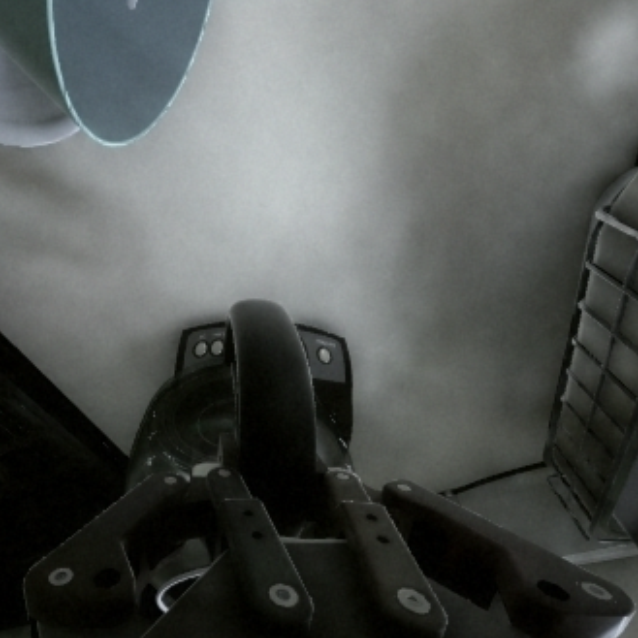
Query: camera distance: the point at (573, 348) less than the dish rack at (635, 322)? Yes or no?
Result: no
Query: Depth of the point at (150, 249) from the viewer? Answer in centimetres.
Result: 26.1 cm
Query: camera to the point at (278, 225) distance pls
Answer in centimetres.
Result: 28.2 cm
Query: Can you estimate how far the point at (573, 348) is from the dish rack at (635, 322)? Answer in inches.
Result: 2.9 in
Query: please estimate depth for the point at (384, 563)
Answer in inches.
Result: 3.0 in
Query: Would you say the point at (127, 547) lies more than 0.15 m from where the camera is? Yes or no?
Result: no
